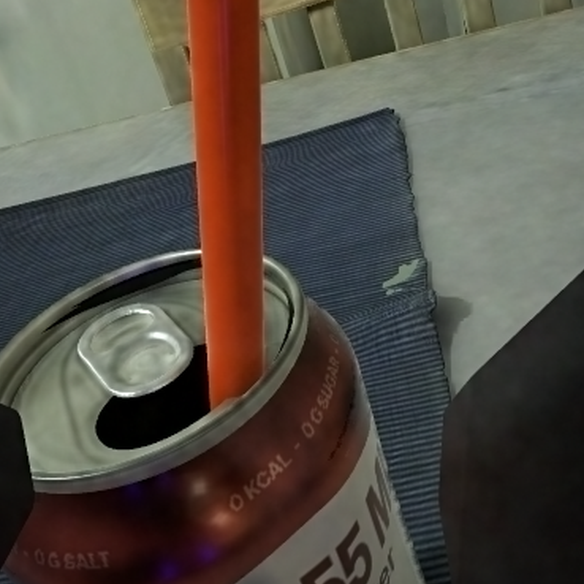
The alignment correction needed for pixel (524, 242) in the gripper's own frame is 9.0 cm to the right and 7.8 cm down.
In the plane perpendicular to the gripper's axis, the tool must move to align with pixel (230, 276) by 0.4 cm to the left and 0.6 cm up.
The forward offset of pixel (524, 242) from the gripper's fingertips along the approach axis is 25.2 cm.
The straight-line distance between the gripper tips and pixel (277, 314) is 5.1 cm.
